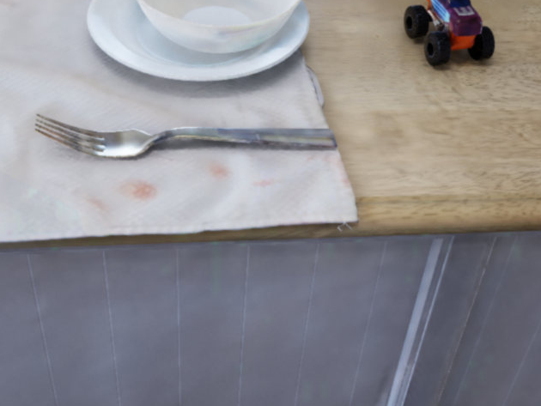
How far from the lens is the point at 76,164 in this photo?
21.80 inches

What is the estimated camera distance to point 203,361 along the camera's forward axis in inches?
27.29

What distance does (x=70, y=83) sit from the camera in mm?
613

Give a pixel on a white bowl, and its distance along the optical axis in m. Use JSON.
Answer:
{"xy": [250, 5], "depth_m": 0.695}

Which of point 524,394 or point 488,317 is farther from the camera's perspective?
point 524,394

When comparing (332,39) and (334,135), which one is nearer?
(334,135)

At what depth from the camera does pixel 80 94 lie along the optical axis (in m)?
0.606

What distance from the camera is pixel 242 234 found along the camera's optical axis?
53.8cm

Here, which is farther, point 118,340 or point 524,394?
point 524,394

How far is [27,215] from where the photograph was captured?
1.696ft

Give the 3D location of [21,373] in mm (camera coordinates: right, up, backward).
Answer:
(-198, -135, -676)

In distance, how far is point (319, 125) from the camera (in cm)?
60.2

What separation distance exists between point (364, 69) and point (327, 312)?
0.637ft

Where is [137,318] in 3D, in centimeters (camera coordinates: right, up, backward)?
(-10.1, -8.7, -64.5)

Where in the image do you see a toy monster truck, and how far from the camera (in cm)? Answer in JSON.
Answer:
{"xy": [455, 2], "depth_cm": 65.8}

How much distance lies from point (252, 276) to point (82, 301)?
12.6 centimetres

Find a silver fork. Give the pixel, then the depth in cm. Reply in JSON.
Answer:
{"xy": [137, 143], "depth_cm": 56.6}

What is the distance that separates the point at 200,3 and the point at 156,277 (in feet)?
0.772

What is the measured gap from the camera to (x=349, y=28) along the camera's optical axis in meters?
0.704

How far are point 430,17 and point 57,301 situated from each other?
1.217 feet
